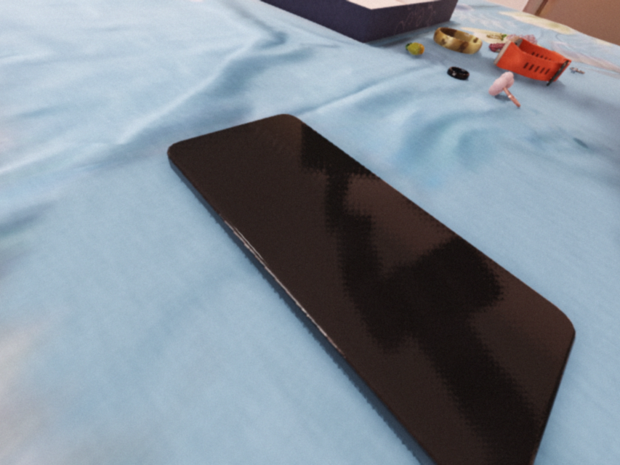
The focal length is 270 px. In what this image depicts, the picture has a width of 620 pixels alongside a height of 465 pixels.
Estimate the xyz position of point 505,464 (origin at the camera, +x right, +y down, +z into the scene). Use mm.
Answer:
(47, 56, 66)

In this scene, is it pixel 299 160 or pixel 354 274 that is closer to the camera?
pixel 354 274

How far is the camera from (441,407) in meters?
0.07

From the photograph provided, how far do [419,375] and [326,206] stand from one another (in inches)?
2.62

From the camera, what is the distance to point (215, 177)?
112mm

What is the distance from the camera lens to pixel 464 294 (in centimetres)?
9.7

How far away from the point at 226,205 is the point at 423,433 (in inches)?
3.63

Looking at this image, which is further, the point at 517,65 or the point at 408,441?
the point at 517,65

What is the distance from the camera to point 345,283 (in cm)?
9.1

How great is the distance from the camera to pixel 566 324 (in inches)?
3.79

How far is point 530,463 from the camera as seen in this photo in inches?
2.66

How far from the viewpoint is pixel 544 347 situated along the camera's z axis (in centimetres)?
8.9

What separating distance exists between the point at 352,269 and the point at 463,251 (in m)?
0.05

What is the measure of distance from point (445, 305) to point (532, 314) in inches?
1.28

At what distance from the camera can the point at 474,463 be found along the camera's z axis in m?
0.07

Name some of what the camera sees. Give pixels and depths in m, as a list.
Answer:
- black phone [350,238]: 0.104 m
- pink bead ring [505,79]: 0.249 m
- brown mottled bangle [458,40]: 0.339 m
- orange smartwatch [524,54]: 0.301 m

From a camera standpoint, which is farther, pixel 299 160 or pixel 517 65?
pixel 517 65

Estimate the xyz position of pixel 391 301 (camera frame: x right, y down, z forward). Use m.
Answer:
(0.027, 0.023, 0.089)
